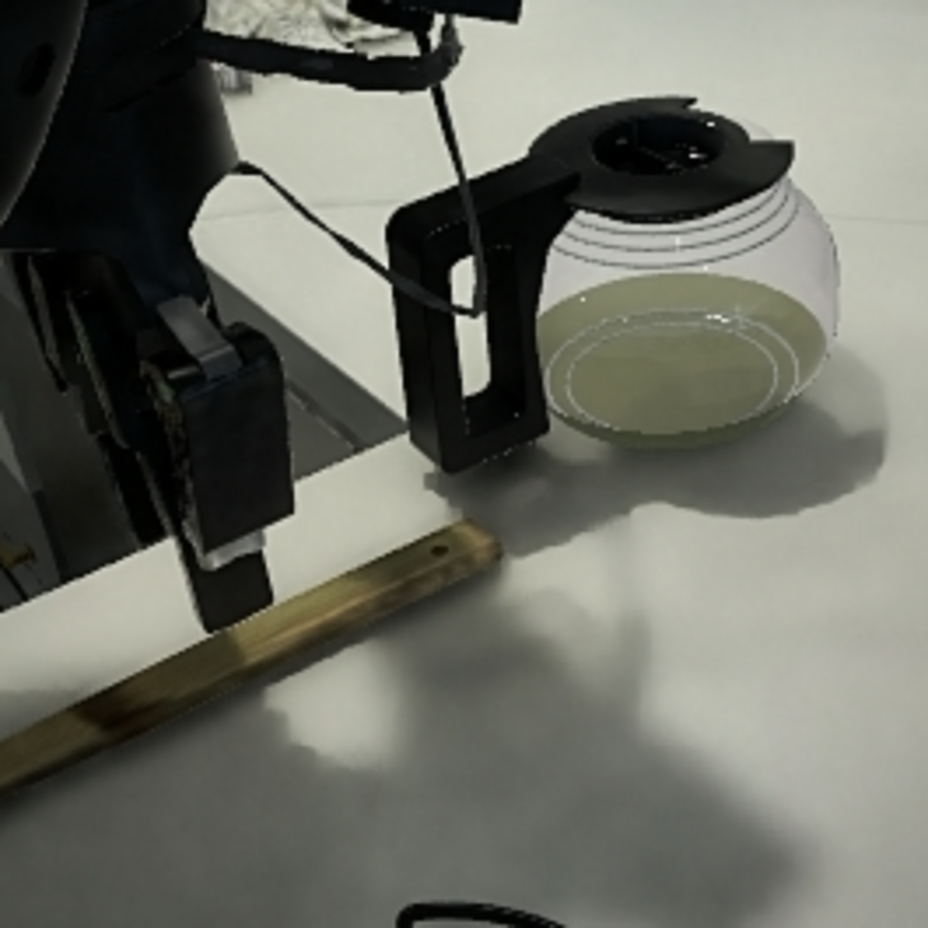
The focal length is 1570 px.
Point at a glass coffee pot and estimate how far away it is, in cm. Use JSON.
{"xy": [656, 299], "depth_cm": 53.2}
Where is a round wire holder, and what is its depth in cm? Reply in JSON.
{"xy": [499, 912], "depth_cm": 30.6}
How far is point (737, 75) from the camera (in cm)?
87.7
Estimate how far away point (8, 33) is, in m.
0.168
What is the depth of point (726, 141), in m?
0.550
